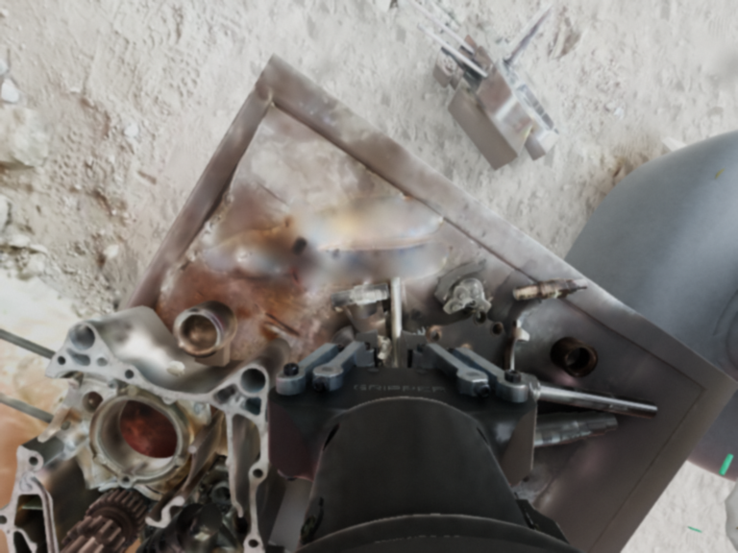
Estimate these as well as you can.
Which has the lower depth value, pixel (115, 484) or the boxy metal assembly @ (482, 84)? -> pixel (115, 484)
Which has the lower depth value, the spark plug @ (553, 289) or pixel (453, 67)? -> spark plug @ (553, 289)
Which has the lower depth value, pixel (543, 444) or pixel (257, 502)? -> pixel (257, 502)
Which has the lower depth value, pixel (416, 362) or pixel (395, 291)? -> pixel (416, 362)
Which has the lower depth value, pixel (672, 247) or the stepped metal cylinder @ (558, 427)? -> stepped metal cylinder @ (558, 427)
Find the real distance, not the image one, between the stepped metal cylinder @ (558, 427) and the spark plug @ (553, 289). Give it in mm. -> 117
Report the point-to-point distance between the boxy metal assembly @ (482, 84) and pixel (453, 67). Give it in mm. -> 76
